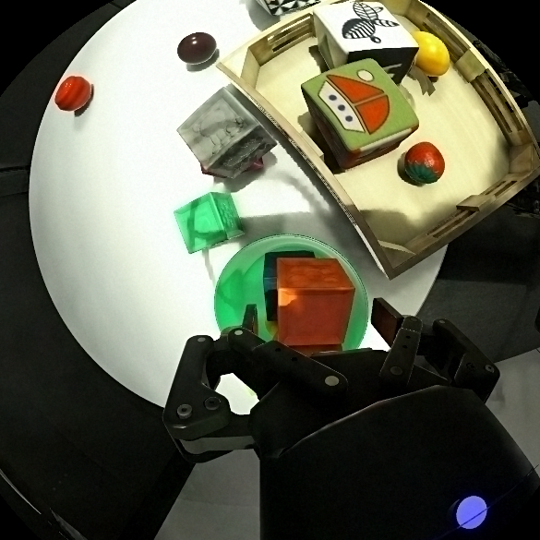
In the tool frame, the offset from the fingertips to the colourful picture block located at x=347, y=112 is 3 cm right, 16 cm up and 2 cm forward.
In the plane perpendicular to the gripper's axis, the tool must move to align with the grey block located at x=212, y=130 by 8 cm left and 14 cm up.
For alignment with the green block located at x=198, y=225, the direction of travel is left.
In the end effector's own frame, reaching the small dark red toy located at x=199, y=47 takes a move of 12 cm left, 30 cm up and 10 cm forward.
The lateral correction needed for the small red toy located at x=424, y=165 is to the right.
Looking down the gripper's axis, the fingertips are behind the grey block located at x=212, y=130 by 2 cm.
